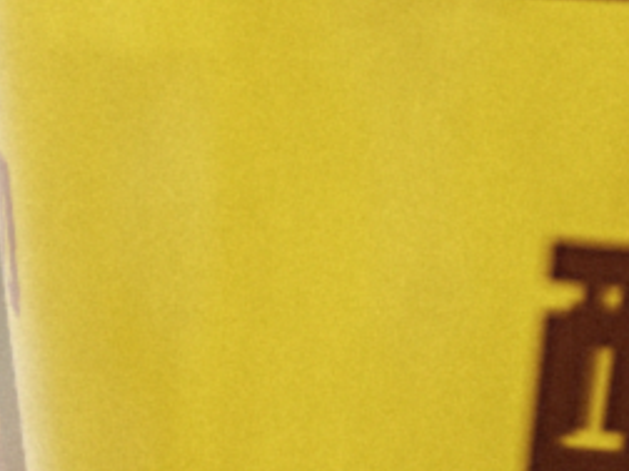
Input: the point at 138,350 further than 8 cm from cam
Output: no
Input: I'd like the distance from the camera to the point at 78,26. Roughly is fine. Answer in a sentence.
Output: Seen from the camera, the point at 78,26 lies at a depth of 5 cm.
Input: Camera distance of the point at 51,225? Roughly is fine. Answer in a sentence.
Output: The range from the camera to the point at 51,225 is 6 cm.
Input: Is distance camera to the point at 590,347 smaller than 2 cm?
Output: no
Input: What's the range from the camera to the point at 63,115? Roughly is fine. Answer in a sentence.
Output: Along the camera's viewing axis, the point at 63,115 is 5 cm out.
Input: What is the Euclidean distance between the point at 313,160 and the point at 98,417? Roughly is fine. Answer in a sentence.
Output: Taking depth into account, the point at 313,160 and the point at 98,417 are 2 cm apart.
